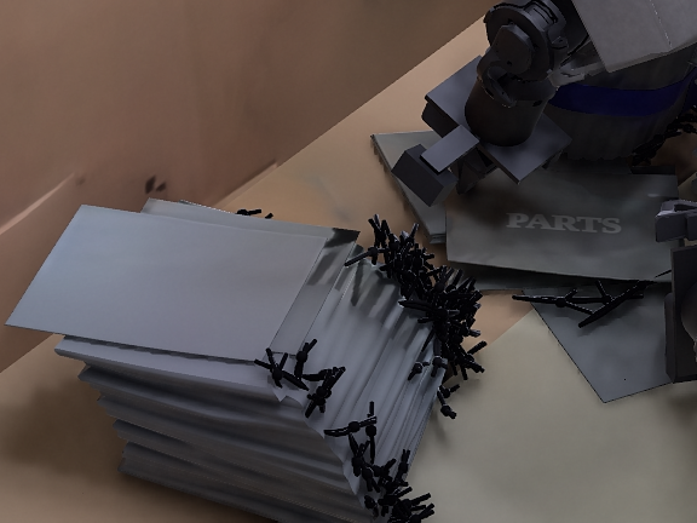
distance from the grey bags near (193,419) to the spot at pixel (243,121) (metres) = 0.36
3D distance between the spot at pixel (22,96) and the spot at pixel (437,67) (metres) = 0.49
the grey bags near (193,419) z-depth (metres) = 2.06
